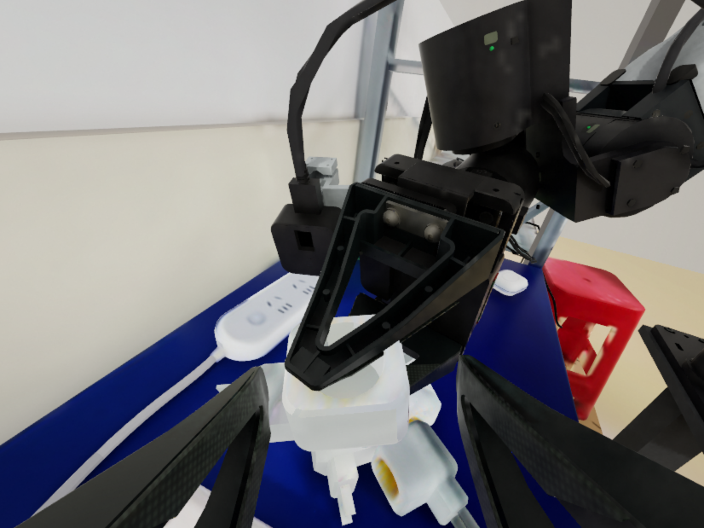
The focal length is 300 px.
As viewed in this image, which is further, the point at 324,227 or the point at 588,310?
the point at 588,310

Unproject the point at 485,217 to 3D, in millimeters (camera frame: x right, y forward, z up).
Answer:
(54, 120, 19)

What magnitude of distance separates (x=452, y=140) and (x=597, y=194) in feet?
0.291

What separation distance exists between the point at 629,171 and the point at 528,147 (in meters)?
0.067

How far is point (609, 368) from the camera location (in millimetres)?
967

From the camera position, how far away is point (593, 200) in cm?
17.0

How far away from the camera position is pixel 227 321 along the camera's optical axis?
0.295 meters

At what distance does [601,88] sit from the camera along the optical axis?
199 mm

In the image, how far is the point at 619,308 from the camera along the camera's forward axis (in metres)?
0.888

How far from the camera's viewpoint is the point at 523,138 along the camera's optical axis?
0.649ft

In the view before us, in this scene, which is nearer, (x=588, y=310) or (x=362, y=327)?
(x=362, y=327)

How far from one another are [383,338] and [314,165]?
136 mm

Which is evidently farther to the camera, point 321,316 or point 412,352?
point 412,352

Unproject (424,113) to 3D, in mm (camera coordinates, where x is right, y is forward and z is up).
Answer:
(54, 224, 111)

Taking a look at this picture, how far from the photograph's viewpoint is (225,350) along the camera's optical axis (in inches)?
11.08

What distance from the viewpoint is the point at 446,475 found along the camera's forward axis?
0.191 meters

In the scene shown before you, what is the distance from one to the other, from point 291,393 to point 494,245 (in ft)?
0.266

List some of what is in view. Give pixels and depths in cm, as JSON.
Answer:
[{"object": "white earbud case", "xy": [512, 281], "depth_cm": 45.4}, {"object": "white plug adapter", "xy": [431, 472], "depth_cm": 19.1}, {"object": "white cable", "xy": [156, 404], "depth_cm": 23.6}]
